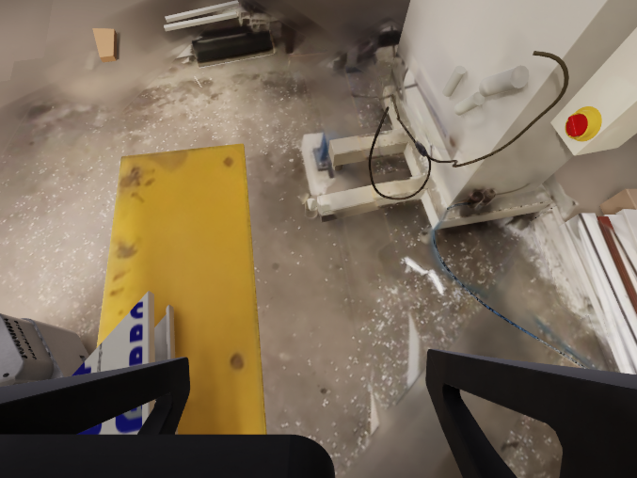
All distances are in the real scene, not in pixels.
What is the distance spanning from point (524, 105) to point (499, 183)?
384mm

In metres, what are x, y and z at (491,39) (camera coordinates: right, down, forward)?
(0.449, -0.517, 0.870)

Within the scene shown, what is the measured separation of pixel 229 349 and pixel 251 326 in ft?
0.07

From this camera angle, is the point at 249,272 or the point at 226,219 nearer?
the point at 249,272

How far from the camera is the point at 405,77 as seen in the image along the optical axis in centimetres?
134.8

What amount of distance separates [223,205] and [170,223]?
0.157 ft

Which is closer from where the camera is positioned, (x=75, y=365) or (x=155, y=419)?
(x=155, y=419)

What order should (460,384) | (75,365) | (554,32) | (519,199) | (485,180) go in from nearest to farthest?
(460,384)
(554,32)
(75,365)
(485,180)
(519,199)

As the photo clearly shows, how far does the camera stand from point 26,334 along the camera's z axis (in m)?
0.82

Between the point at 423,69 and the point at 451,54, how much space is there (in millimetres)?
172

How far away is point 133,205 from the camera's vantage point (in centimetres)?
28.4

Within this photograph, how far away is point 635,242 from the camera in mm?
1199

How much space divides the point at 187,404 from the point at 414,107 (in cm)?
135.9

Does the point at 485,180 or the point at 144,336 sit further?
the point at 485,180

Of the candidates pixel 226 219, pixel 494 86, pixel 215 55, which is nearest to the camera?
pixel 226 219

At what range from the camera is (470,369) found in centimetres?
8.8

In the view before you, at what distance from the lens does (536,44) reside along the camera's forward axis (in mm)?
746

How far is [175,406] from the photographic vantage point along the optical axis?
0.10m

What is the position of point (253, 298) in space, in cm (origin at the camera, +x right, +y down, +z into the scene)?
(-5.2, 4.8, 25.2)

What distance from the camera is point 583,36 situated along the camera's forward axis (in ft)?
2.15

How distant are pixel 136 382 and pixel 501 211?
136.8cm

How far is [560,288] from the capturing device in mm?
1236

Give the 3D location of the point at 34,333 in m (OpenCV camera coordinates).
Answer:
(-0.791, 0.264, 0.854)
